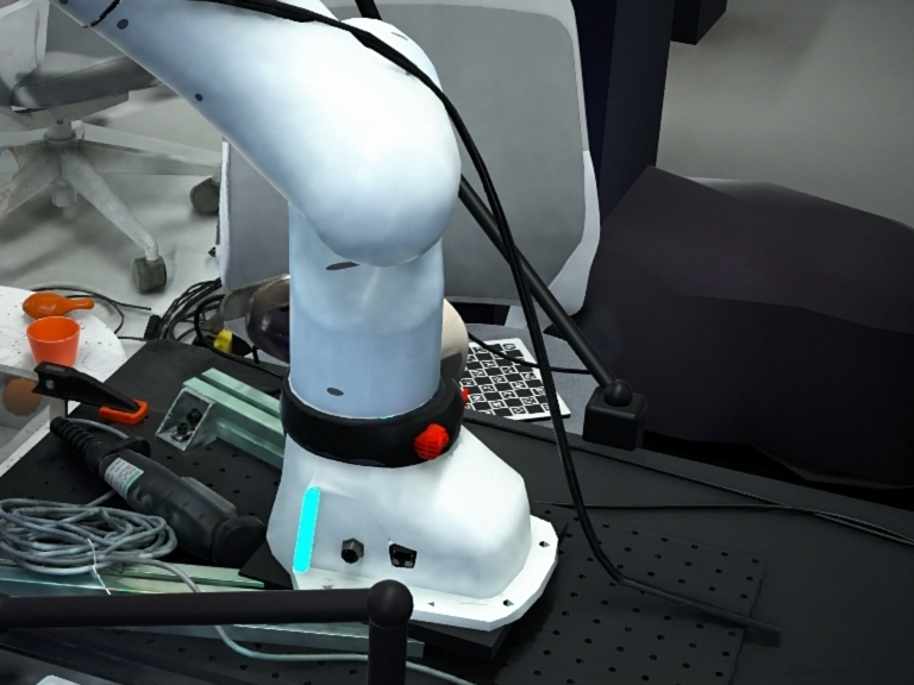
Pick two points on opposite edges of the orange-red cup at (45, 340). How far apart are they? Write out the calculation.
True span ≈ 5.3 cm
Edges: (28, 339), (78, 342)
Span in the image = √((78 - 28)² + (342 - 339)²) = 50 px
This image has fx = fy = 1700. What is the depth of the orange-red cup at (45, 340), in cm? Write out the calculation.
Depth = focal length × true span / span in the image = 1700 × 5.3 / 50 = 180.2 cm
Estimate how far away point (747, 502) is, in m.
1.483
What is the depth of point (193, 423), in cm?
150.9
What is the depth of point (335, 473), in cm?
122.5
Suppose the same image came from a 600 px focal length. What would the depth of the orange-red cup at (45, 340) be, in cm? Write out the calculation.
Depth = focal length × true span / span in the image = 600 × 5.3 / 50 = 63.6 cm
